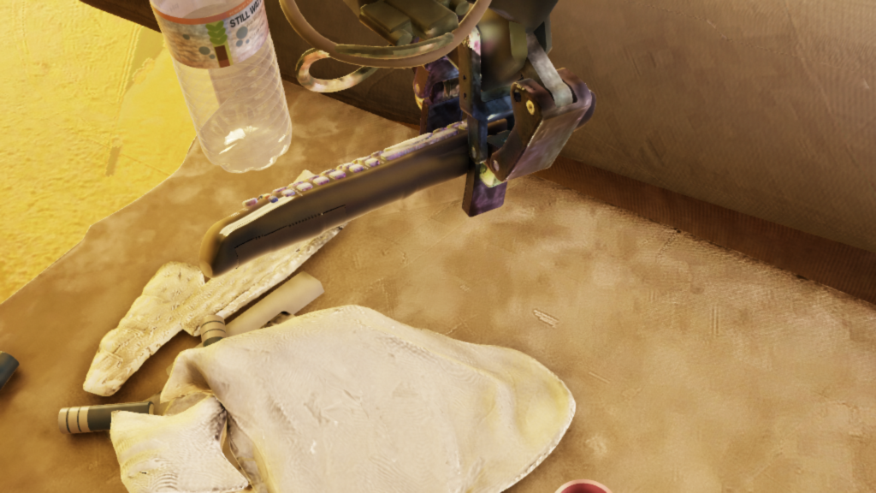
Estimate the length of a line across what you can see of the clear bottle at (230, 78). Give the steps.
Actual span ≈ 6.1 cm
Opposite edges: (181, 90), (278, 68)
Apparent span = √((278 − 181)² + (90 − 68)²) = 99 px
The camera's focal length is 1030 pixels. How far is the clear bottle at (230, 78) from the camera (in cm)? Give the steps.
Depth = focal length × actual span ÷ apparent span = 1030 × 6.1 ÷ 99 = 63.5 cm
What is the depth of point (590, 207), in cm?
64.4
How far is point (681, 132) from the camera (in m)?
0.585
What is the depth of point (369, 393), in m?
0.512
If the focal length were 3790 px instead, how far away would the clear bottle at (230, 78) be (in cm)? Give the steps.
Depth = focal length × actual span ÷ apparent span = 3790 × 6.1 ÷ 99 = 233.5 cm
